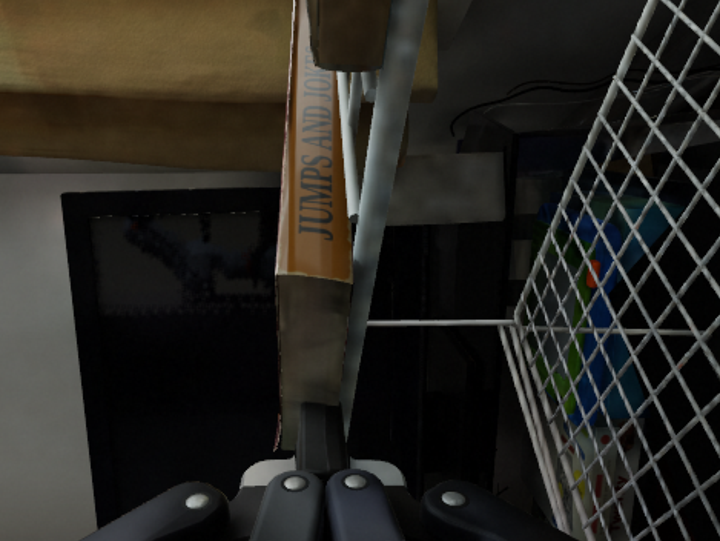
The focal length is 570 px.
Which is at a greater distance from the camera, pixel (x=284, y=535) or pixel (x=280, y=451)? Pixel (x=280, y=451).
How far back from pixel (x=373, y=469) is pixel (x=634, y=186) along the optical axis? Approx. 843 millimetres.
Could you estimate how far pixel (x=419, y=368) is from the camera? Approx. 1073 millimetres.
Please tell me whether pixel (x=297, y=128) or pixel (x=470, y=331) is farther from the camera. Pixel (x=470, y=331).
